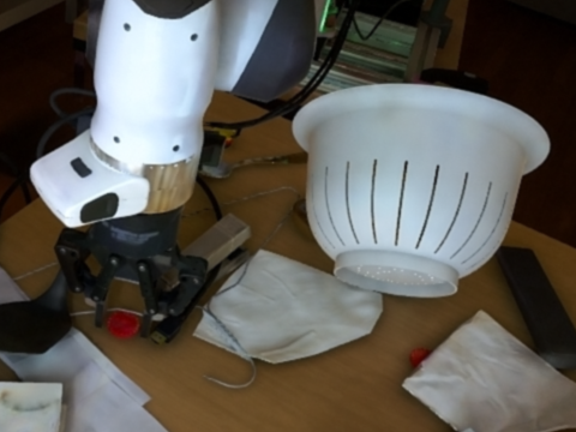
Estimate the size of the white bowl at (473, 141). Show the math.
True size ≈ 20.5 cm
Opposite edges: (306, 190), (518, 190)
Apparent size = 518 - 306 = 212 px
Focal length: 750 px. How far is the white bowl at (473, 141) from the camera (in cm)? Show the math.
Distance from the camera = focal length × true size / apparent size = 750 × 20.5 / 212 = 72.5 cm
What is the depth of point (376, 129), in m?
0.715
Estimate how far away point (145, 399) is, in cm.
68.4
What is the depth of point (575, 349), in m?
0.783
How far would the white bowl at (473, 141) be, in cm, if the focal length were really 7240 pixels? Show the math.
Distance from the camera = focal length × true size / apparent size = 7240 × 20.5 / 212 = 700.1 cm
